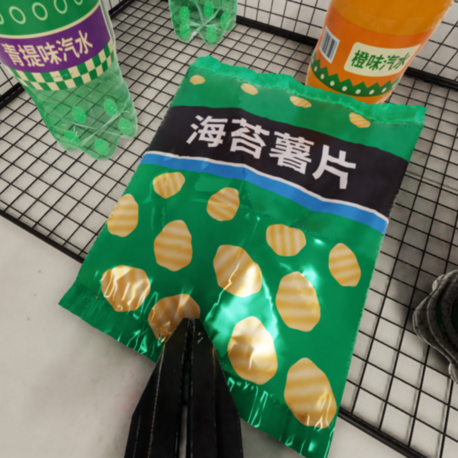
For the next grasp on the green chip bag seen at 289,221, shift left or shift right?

right

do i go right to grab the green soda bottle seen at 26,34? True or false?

False.

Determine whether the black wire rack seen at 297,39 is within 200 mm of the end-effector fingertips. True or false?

False.

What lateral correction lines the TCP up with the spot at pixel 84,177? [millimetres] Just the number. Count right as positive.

-77

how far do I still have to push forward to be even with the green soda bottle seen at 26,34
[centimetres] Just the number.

6.1

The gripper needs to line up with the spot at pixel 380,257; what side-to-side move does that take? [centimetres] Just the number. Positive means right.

+10.9

